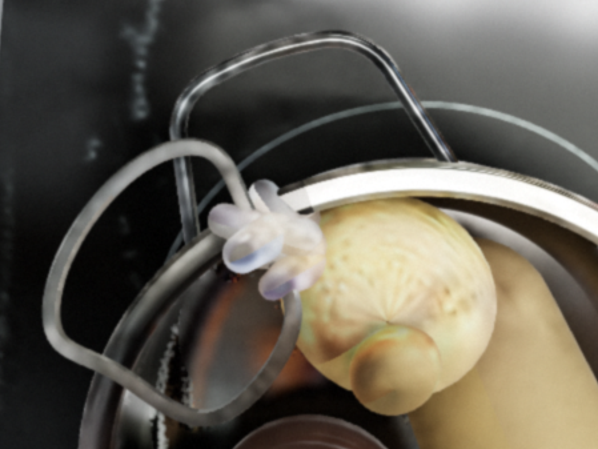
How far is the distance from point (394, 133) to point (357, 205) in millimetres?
32

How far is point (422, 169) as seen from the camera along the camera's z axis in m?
0.154

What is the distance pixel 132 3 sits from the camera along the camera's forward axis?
0.185m

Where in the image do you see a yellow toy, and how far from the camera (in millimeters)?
(481, 397), 168 millimeters

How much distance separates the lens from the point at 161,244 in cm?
19.6

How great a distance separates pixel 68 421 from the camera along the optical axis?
0.206 meters

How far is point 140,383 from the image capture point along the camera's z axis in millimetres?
155

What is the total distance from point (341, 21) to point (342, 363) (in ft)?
0.185

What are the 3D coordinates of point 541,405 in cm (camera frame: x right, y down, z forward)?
(3.5, 2.6, 16.9)

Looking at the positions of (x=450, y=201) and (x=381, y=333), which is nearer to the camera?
(x=381, y=333)

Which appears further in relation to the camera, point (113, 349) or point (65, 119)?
point (65, 119)

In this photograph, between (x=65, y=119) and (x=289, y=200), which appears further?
(x=65, y=119)

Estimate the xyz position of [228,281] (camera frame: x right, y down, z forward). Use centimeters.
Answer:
(-1.2, 0.9, 19.5)

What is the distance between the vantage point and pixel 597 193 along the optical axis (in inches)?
7.42

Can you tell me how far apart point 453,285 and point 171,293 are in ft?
0.125

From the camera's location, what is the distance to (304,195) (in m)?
0.156

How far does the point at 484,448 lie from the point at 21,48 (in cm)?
9.5

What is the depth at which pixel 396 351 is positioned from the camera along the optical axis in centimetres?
14.8
